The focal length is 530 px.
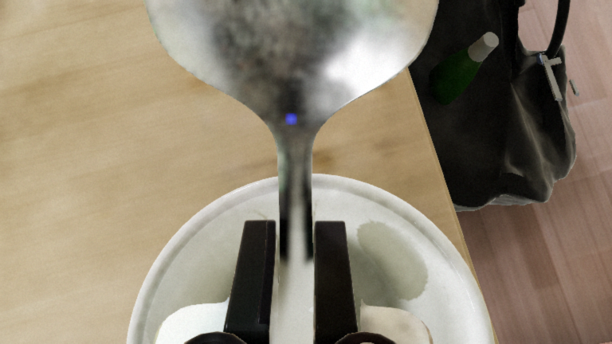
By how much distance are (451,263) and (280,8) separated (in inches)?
2.76

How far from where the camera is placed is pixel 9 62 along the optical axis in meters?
0.24

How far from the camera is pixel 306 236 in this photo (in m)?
0.12

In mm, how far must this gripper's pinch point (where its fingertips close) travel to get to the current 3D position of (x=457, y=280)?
37

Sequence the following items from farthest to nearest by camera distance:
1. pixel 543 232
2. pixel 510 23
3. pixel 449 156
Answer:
pixel 543 232, pixel 510 23, pixel 449 156

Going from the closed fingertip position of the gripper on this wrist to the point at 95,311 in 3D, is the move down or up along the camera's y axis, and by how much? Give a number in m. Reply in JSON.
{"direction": "down", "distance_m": 0.037}

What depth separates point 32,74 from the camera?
9.25 inches

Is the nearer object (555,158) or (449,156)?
(449,156)

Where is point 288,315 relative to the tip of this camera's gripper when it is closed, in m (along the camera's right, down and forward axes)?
(-0.003, 0.021, 0.027)

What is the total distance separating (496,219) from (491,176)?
34.6 centimetres

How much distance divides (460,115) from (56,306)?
795 mm

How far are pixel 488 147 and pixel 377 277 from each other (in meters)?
0.75

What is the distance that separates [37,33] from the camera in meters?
0.24

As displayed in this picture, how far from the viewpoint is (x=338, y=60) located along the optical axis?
9.0 cm

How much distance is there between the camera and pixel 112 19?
0.24 meters

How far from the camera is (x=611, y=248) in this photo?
1.13 metres

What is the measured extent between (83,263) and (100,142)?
0.05 meters

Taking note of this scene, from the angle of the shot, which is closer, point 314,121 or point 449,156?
point 314,121

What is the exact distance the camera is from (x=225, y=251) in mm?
169

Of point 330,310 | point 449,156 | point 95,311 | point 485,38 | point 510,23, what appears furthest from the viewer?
point 510,23

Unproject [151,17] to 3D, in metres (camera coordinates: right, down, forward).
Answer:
(-0.023, -0.023, 0.077)

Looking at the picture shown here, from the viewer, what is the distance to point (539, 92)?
40.86 inches

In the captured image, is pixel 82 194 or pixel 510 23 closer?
pixel 82 194

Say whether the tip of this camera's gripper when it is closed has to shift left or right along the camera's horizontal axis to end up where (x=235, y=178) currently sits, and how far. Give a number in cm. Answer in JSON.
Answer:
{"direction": "left", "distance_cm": 2.8}

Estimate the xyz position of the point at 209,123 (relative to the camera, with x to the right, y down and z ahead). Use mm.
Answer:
(-42, -21, 230)

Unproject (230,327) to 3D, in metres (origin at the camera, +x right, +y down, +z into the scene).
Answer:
(-0.012, 0.025, 0.085)

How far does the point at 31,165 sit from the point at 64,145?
0.64 inches
